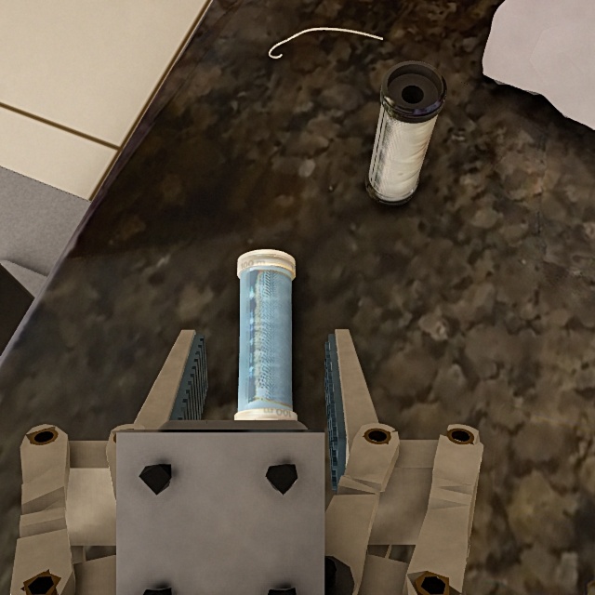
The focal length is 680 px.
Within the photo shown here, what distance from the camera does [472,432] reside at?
0.499 ft

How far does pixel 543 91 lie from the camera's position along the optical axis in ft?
0.872

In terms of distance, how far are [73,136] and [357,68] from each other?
3.640 feet

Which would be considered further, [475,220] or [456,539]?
[475,220]

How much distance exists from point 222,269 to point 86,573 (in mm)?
144

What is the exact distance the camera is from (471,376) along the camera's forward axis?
0.238 m

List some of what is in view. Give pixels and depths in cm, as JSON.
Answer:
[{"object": "white thread spool", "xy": [406, 110], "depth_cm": 20.7}, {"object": "light blue thread spool", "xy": [264, 356], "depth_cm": 22.0}]

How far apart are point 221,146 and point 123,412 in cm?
11.0

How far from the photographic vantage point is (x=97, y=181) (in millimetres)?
1245

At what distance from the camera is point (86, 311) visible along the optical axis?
0.246 m

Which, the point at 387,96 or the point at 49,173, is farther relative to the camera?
the point at 49,173

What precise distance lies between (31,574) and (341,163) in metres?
0.193

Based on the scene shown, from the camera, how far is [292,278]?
0.242m

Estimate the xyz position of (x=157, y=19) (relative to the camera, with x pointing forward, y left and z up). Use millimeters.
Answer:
(1379, 283, 563)

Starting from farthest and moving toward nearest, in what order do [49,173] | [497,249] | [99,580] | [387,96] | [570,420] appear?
1. [49,173]
2. [497,249]
3. [570,420]
4. [387,96]
5. [99,580]

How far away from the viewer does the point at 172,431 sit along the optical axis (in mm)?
89

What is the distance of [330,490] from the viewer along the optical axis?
22.4 cm

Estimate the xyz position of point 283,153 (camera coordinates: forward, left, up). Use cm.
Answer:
(27.0, 0.6, 5.7)
